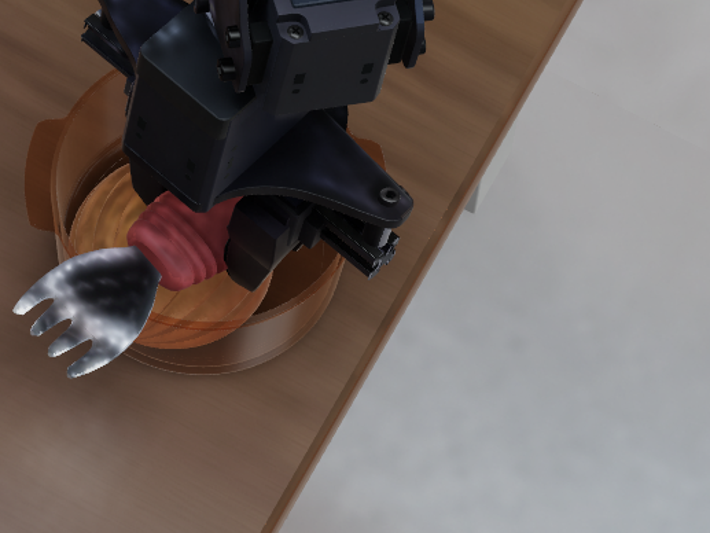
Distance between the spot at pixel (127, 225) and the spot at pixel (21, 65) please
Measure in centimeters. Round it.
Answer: 7 cm
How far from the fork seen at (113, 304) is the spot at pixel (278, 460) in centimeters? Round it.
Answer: 7 cm
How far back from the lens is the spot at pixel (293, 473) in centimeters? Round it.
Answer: 92 cm
